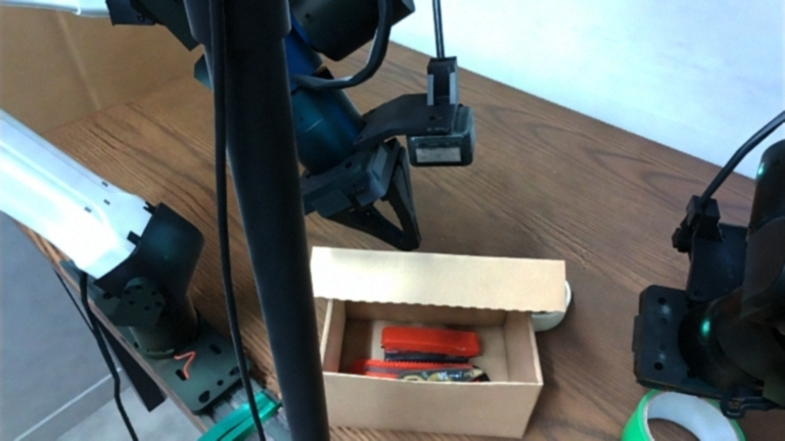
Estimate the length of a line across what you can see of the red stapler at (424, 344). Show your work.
True span ≈ 10.2 cm
Edge pixels: (381, 344), (479, 346)
Span in the image = √((479 - 381)² + (346 - 344)²) = 98 px
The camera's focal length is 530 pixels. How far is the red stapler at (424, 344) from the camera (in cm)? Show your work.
Depth = focal length × true span / span in the image = 530 × 10.2 / 98 = 55.2 cm
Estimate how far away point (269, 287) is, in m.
0.226
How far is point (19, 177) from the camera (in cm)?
38.9
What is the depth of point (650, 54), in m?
0.838
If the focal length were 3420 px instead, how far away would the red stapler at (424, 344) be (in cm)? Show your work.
Depth = focal length × true span / span in the image = 3420 × 10.2 / 98 = 356.0 cm
